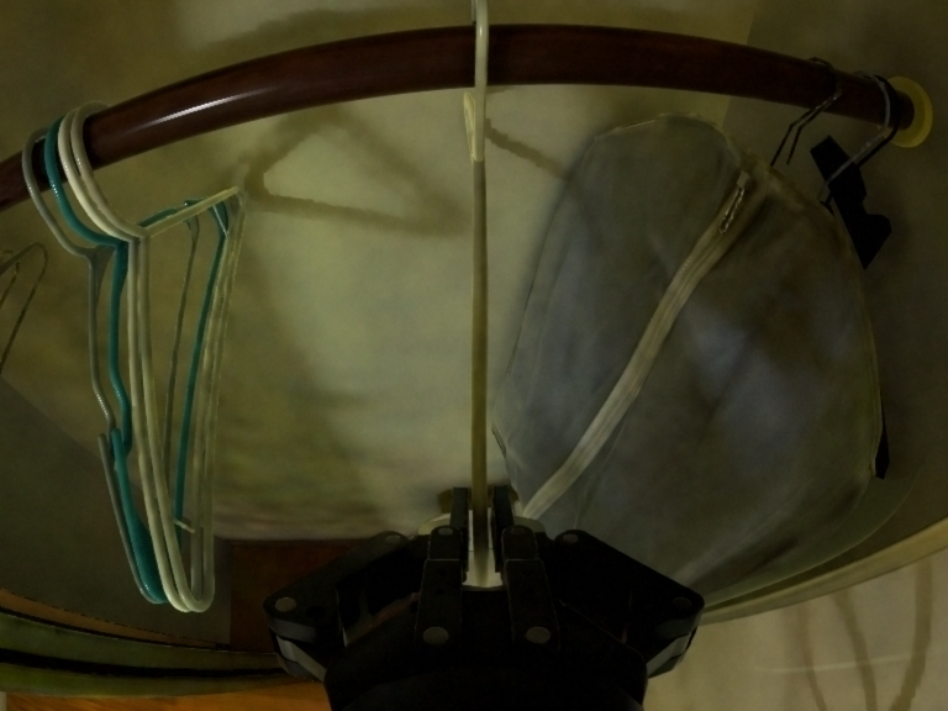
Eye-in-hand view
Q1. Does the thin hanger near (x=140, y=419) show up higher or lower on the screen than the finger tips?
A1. In the image, the thin hanger near (x=140, y=419) appears higher than the finger tips.

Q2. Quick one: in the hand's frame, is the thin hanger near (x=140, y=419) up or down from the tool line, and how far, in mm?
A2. The gripper's vertical error to the thin hanger near (x=140, y=419), expressed in its own frame, is 27mm up.

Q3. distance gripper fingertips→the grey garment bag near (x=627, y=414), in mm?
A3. Around 290mm to the grey garment bag near (x=627, y=414).

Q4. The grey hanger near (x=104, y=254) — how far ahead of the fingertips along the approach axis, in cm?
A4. The grey hanger near (x=104, y=254): 6.8cm.

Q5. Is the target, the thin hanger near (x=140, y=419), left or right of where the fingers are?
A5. left

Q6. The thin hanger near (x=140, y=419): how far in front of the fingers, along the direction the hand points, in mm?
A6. 24mm from the fingertips.

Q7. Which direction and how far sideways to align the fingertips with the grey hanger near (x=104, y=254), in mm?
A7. Just about 256mm to the left.

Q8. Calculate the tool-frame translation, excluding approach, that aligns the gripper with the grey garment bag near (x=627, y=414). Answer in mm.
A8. Move the gripper 151mm to the right and 39mm down.

